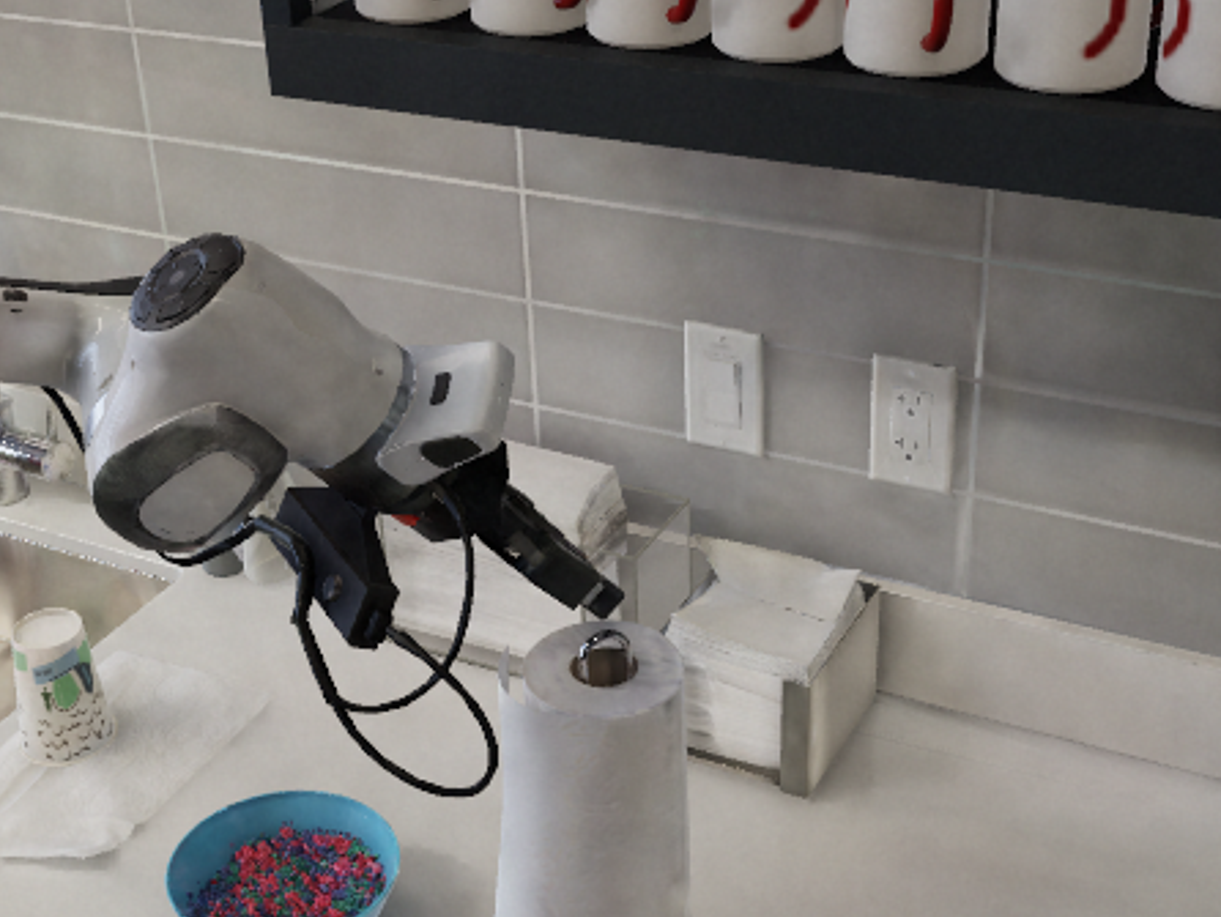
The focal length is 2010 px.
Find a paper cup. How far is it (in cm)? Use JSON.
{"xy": [72, 704], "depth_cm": 171.6}
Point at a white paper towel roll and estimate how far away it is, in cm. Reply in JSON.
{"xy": [562, 877], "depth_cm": 126.9}
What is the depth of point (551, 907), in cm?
128.5
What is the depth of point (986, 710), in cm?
169.4
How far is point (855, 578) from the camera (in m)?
1.65
